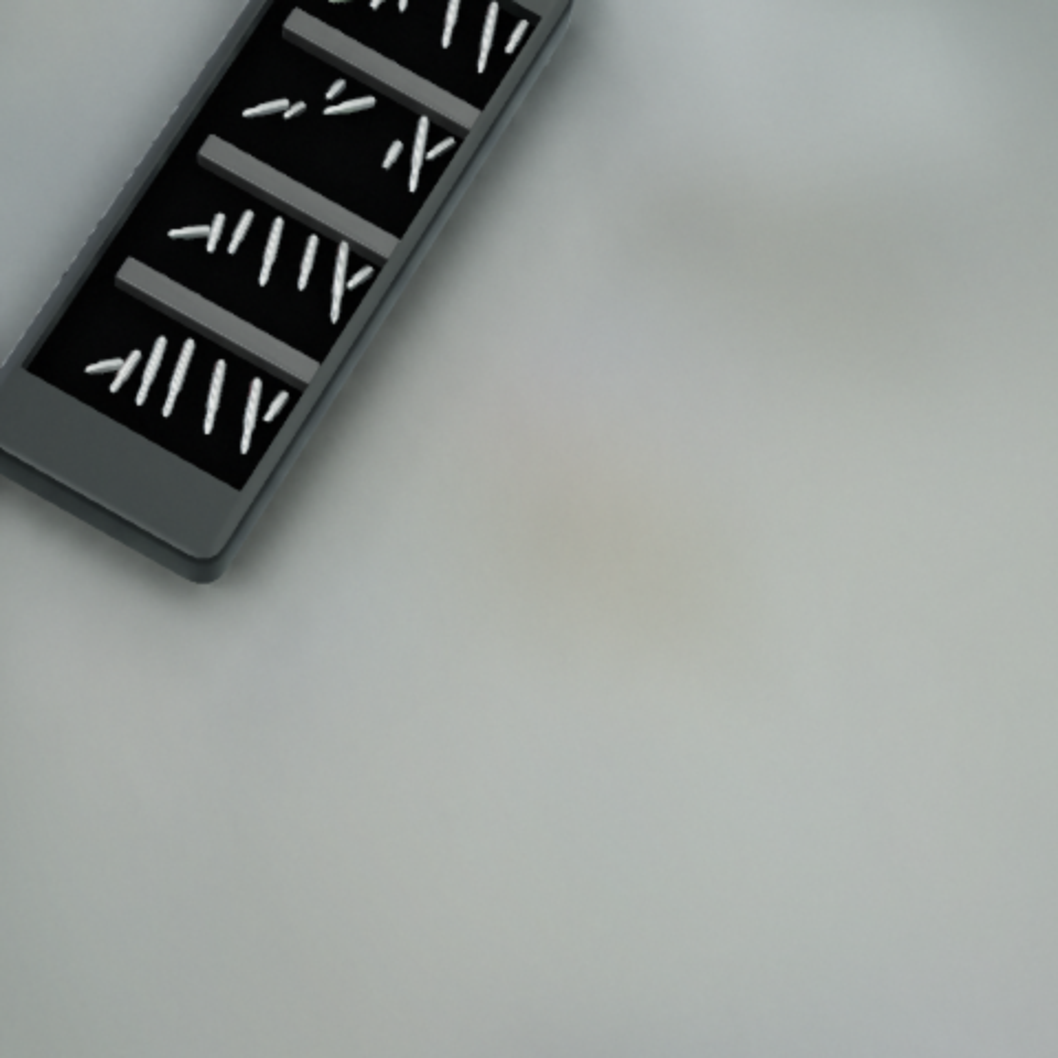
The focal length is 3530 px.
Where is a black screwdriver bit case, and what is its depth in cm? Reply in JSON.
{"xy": [201, 250], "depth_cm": 69.6}
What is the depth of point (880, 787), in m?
0.69
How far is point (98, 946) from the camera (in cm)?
66.1
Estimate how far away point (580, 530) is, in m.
0.70
